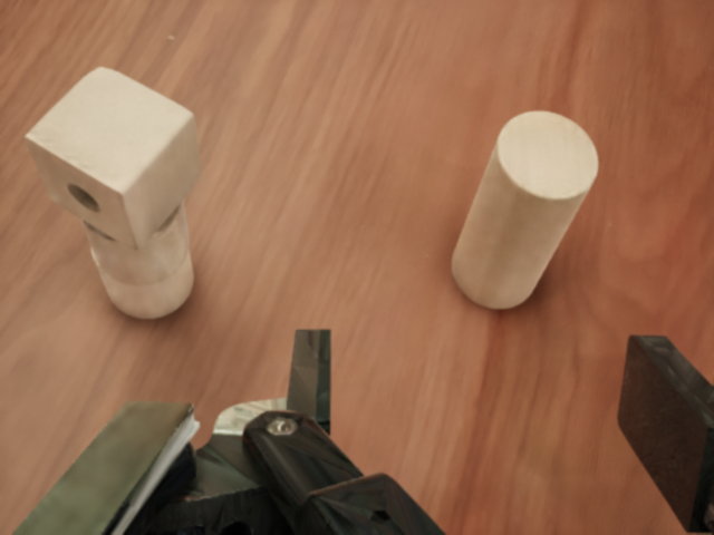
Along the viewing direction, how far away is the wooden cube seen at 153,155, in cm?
19.0
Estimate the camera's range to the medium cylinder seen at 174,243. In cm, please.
22.9
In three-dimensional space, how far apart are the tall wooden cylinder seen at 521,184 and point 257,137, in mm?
113
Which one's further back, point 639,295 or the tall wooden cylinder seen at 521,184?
point 639,295
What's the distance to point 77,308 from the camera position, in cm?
26.7
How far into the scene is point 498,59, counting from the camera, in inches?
13.1
